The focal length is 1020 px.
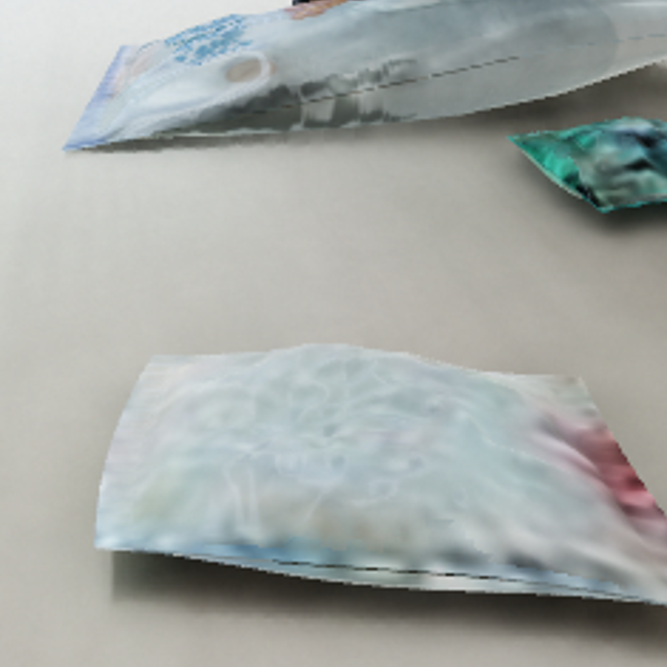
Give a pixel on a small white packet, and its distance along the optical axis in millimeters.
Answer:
(296, 449), 118 millimeters

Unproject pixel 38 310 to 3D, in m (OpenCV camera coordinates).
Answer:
(-0.052, -0.004, 0.177)

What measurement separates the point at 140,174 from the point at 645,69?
0.176m

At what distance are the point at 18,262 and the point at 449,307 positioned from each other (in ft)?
0.272

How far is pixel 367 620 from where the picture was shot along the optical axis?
0.357 feet

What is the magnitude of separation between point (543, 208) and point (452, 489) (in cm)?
12.8

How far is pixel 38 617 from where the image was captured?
4.19 inches

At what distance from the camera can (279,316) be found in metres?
0.178

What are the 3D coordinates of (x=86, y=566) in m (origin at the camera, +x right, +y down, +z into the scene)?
(-0.029, 0.027, 0.115)

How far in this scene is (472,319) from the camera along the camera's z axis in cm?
17.8

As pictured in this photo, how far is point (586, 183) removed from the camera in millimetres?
223

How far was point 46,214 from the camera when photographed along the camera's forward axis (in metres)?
0.221

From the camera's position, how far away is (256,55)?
10.94 inches

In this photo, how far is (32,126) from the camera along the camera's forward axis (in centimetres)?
28.3

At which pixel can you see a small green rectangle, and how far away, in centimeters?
[628,180], 22.4 centimeters

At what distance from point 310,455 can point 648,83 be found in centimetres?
24.6
